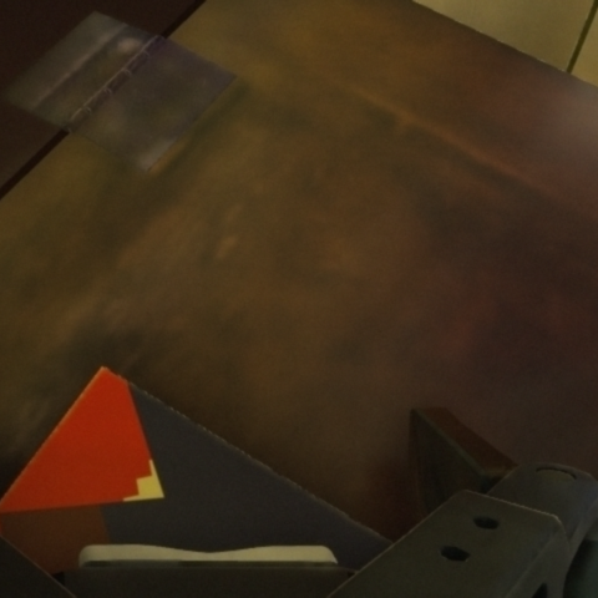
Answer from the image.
How far does the surface at (273, 60) lie from the point of view of this shot?
21.3 centimetres
How far does the surface at (97, 36) lie from the point of view of this shot?
22.0 centimetres
How far does the surface at (192, 244) lie from the point of view of this shot?
18.4 centimetres
How far to the left or right of where the gripper is pointing is the surface at (97, 36)?
3.2 centimetres left
Do the fingers need to come up or go down in the wrist cam's view to aim at the surface at (97, 36)?
Up
